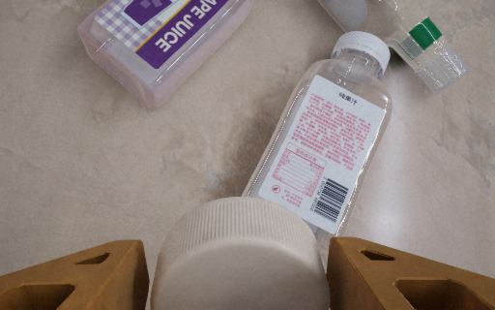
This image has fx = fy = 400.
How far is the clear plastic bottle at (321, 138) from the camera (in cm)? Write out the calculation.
Real size ≈ 6.5 cm
Endpoints: (280, 119), (371, 163)
Apparent size = √((371 - 280)² + (163 - 119)²) = 101 px
Depth = focal length · real size / apparent size = 400 · 6.5 / 101 = 25.7 cm
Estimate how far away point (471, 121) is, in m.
0.326
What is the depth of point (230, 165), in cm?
28.5
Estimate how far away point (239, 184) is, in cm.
28.2
